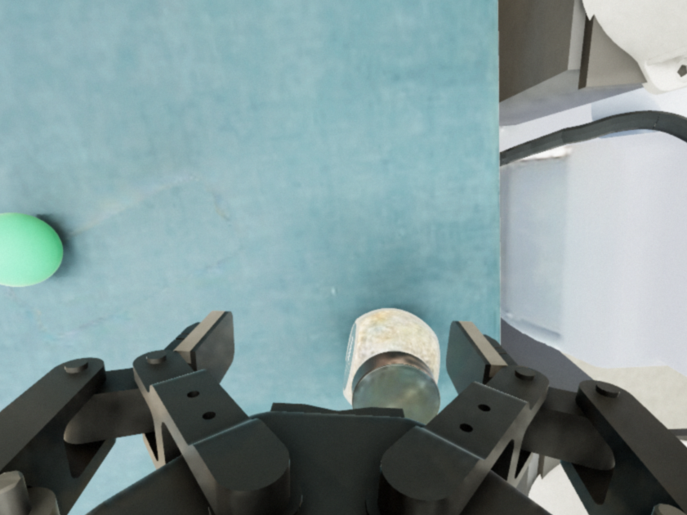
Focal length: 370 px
end effector tip to the glass jar located at [415, 336] distance:
157mm
the point at [283, 88] forward offset from the fingertips along the gripper's pointing direction:
202mm
the green ball lateral offset from the gripper axis:
260mm left
fingertip move to the point at [535, 16]:
175mm right; 200mm up; 267mm forward
range to the point at [112, 28] from gripper tips:
327mm
required vertical TCP shift to the green ball, wrist frame:
11mm up
